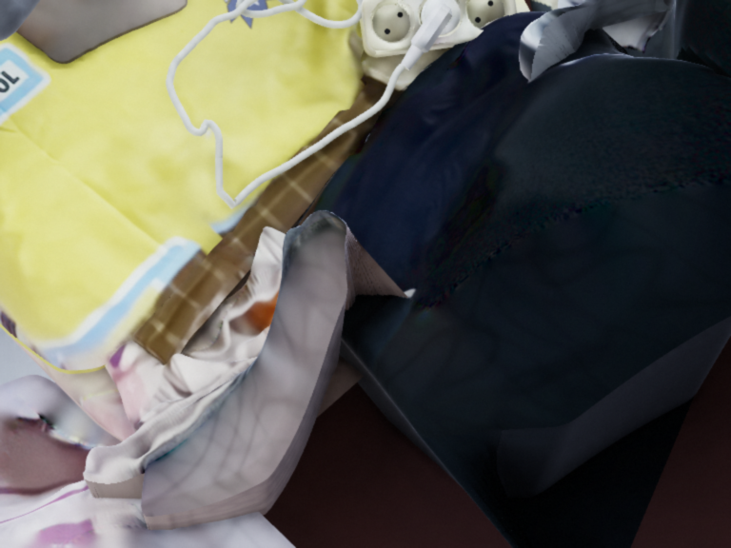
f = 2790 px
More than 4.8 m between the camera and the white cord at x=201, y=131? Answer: Nope
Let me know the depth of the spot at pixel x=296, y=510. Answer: 2.48 m
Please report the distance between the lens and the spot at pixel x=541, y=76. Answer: 2.41 m
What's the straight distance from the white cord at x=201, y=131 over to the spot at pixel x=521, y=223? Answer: 0.29 m
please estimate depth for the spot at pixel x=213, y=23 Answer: 2.44 m
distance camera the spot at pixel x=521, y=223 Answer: 2.32 m
